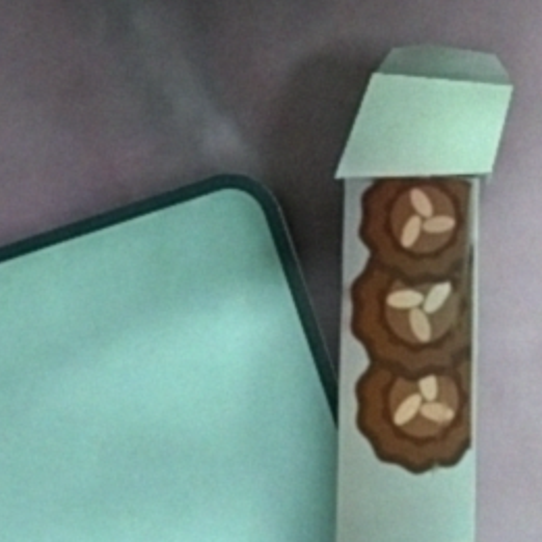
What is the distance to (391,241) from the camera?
0.575 ft

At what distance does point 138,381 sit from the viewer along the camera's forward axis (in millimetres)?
224

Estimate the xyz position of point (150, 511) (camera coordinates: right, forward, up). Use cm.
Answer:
(-3.7, 22.5, -7.6)

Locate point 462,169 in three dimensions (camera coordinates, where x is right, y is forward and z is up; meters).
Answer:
(0.049, 0.172, 0.026)

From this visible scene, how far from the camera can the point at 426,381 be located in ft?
0.57

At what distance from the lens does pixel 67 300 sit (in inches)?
8.95

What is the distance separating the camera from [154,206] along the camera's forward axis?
22.1 centimetres

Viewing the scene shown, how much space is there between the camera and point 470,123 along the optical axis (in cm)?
17.2

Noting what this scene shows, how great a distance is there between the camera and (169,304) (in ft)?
0.73

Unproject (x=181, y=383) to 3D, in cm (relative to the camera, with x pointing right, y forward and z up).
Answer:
(-2.6, 22.2, -3.5)

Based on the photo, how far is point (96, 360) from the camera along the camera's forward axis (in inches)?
8.91

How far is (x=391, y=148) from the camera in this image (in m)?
0.17

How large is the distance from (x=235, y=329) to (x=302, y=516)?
0.205 feet
